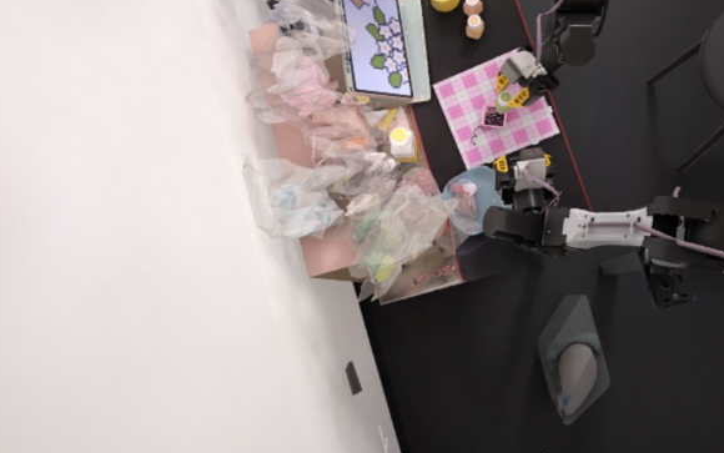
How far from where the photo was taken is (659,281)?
127.5 cm

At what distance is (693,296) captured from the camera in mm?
1253

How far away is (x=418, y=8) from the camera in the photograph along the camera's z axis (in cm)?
144.7

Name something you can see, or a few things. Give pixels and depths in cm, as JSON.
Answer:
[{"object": "tablet", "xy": [385, 65], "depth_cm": 138.4}]

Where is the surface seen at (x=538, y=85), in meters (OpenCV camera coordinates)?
(0.331, -0.264, 1.180)

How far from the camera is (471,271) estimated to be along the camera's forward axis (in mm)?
1365

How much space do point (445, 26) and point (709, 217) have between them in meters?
0.764

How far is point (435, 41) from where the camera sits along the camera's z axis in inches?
56.55

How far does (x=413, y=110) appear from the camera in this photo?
1.430m

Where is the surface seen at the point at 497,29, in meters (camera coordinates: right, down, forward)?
(0.302, -0.441, 1.409)

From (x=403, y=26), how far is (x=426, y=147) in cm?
28.9

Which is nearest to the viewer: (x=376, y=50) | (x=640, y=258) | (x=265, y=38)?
(x=640, y=258)

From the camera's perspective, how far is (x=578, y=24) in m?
1.064

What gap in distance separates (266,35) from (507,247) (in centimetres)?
76.3

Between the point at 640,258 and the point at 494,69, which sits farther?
the point at 494,69

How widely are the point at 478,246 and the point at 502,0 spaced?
55.5 centimetres

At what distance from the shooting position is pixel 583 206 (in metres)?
1.329

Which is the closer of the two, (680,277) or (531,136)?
(680,277)
